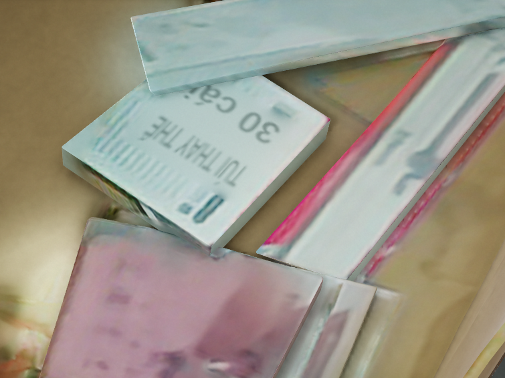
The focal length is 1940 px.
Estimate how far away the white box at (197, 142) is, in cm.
165.7
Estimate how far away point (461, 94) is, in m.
1.703
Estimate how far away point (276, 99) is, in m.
1.671
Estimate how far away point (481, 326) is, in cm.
153.6
